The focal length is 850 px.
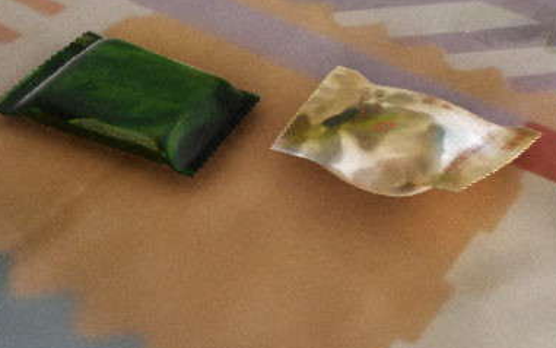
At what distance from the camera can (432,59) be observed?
344 mm

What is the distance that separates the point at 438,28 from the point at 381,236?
0.396 feet

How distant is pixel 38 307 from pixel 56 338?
0.044ft

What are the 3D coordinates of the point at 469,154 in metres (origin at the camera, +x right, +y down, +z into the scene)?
(0.060, -0.006, 0.262)

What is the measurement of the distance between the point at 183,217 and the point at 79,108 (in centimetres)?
5.9

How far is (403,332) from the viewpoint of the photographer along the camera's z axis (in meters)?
0.252

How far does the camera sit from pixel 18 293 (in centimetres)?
27.4

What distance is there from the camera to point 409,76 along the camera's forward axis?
1.106 ft

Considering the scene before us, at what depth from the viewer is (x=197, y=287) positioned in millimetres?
270

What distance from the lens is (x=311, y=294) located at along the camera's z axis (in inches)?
10.41

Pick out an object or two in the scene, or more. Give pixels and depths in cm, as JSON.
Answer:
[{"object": "dark green snack packet", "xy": [184, 100], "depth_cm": 31.2}, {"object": "beige snack bag", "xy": [404, 133], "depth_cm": 26.2}]

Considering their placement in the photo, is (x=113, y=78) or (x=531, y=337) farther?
(x=113, y=78)

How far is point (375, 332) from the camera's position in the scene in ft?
0.830

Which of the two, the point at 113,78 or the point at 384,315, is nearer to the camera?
the point at 384,315

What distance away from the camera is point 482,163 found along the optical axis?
0.262m

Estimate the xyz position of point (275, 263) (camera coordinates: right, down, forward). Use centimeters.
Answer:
(-0.1, 2.8, 27.4)

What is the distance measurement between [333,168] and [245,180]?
46 mm
